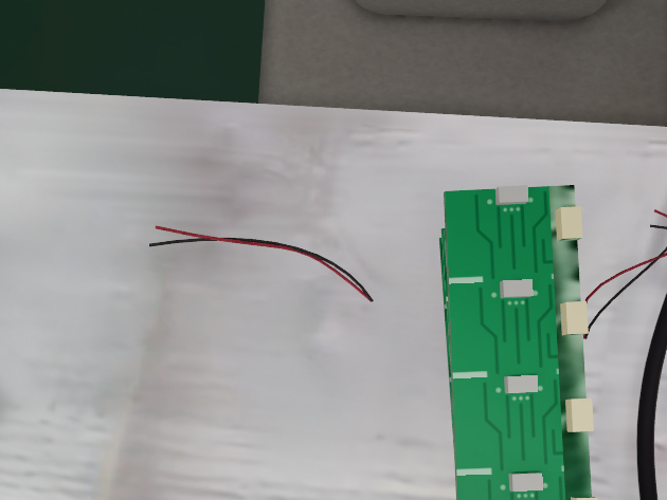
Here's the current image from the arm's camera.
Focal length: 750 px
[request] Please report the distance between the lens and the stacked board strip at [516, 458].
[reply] 0.175 m.
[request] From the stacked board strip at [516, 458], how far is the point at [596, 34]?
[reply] 0.627 m.
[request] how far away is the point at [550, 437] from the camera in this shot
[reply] 0.176 m.
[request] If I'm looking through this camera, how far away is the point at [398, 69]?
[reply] 0.710 m.
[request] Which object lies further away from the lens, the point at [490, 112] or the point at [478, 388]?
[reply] The point at [490, 112].
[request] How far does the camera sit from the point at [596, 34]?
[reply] 0.714 m.
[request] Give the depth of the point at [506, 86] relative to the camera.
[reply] 0.707 m.
